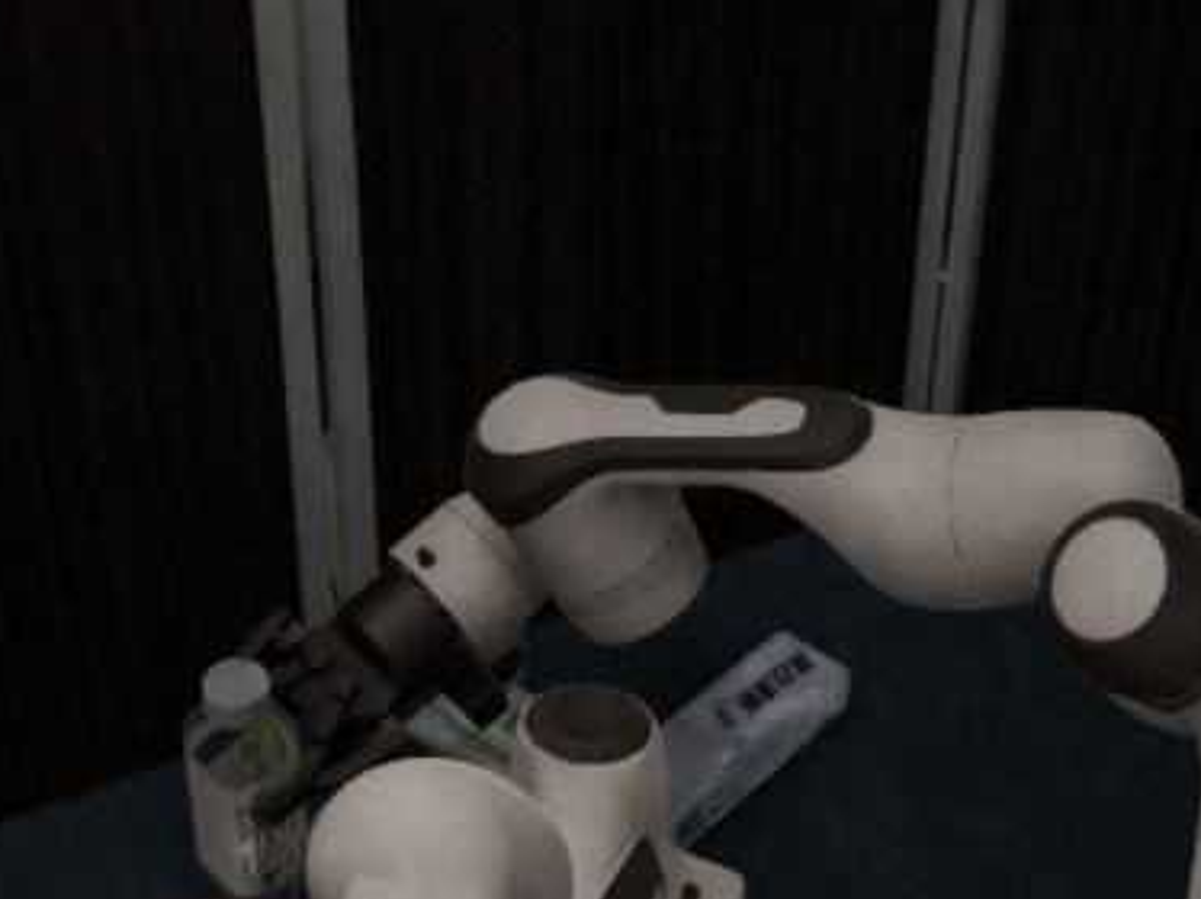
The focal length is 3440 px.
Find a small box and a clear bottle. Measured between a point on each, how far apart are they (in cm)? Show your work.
Small box: pixel (708, 749), depth ≈ 235.0 cm
Clear bottle: pixel (261, 871), depth ≈ 214.9 cm
Difference across the image ≈ 28.0 cm
Depth difference = 235.0 - 214.9 = 20.1 cm
Distance = sqrt(difference across the image^2 + depth difference^2) = sqrt(28.0^2 + 20.1^2) = 34.5 cm
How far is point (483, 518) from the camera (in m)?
2.116
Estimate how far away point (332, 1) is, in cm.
241.6
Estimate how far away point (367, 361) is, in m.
2.705
